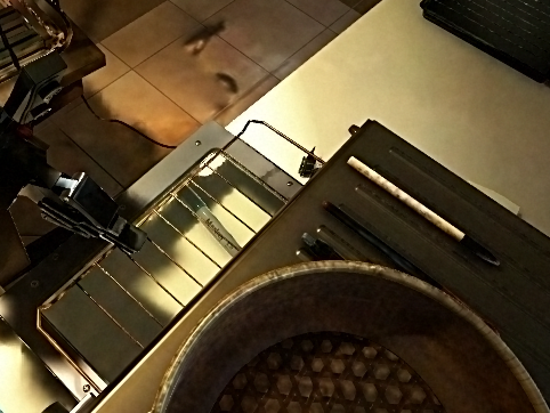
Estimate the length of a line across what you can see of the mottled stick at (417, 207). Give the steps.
Physical size ≈ 14.8 cm
Opposite edges: (348, 159), (499, 263)
Size in the image = √((499 - 348)² + (263 - 159)²) = 183 px
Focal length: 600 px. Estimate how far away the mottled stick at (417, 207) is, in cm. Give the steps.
Depth = focal length × physical size / size in the image = 600 × 14.8 / 183 = 48.5 cm
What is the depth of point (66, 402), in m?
0.642
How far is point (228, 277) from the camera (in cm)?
47.0
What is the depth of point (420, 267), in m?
0.486
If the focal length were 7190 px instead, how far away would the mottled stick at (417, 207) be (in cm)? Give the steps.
Depth = focal length × physical size / size in the image = 7190 × 14.8 / 183 = 581.5 cm
